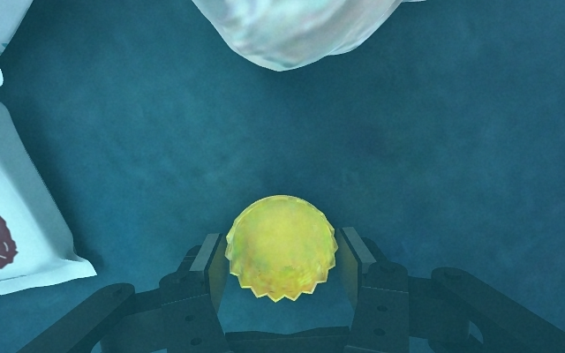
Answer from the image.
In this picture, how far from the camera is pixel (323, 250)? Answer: 16.0 centimetres
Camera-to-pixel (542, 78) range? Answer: 15.9 centimetres
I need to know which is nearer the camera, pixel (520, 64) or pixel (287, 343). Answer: pixel (287, 343)
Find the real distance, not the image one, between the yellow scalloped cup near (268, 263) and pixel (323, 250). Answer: 2.8 centimetres
